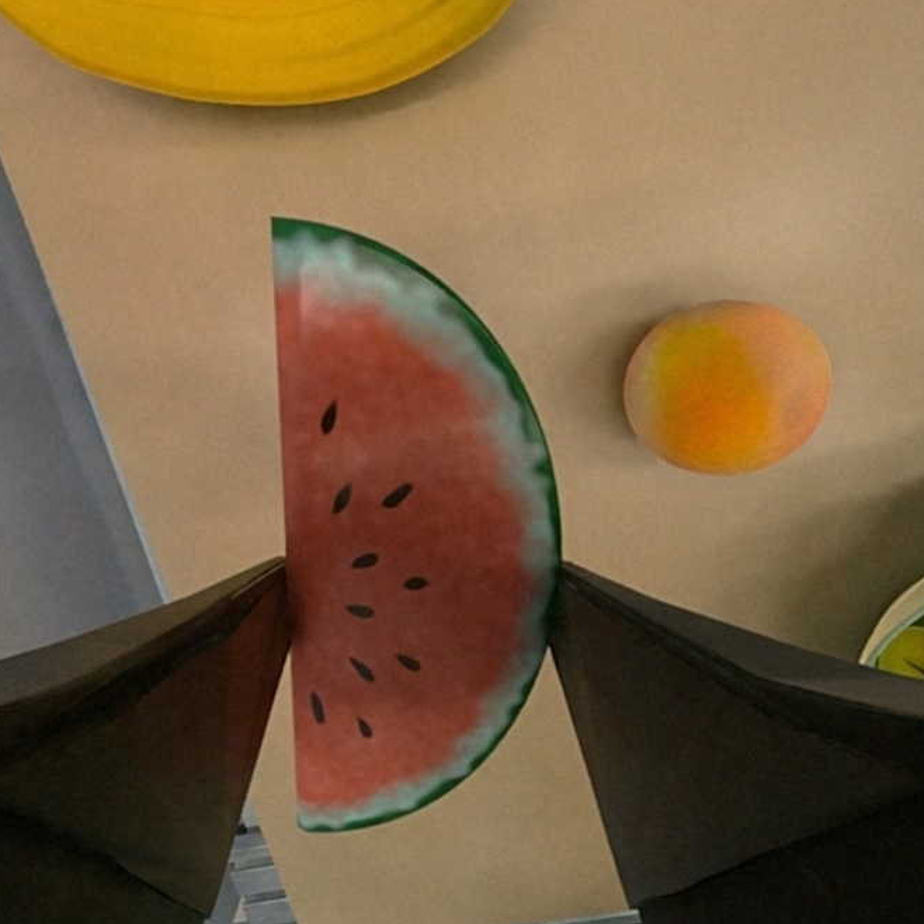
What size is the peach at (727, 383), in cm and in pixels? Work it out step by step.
True size: about 7.2 cm
Edges: (727, 299), (727, 475)
Size in pixels = 475 - 299 = 176 px
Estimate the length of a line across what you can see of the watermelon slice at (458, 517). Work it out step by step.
True size: about 5.8 cm
Edges: (283, 525), (560, 513)
Size in pixels = sqrt((560 - 283)^2 + (525 - 513)^2) = 277 px
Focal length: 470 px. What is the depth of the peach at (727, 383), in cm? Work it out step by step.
Distance = focal length * true size / size in pixels = 470 * 7.2 / 176 = 19.2 cm
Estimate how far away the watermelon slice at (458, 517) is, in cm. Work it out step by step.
Distance = focal length * true size / size in pixels = 470 * 5.8 / 277 = 9.8 cm
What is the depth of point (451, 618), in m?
0.105
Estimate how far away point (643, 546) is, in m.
0.264
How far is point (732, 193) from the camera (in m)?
0.225
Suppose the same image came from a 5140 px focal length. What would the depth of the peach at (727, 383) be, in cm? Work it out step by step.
Distance = focal length * true size / size in pixels = 5140 * 7.2 / 176 = 210.3 cm
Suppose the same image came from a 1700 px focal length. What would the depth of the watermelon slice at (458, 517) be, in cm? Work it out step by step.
Distance = focal length * true size / size in pixels = 1700 * 5.8 / 277 = 35.6 cm
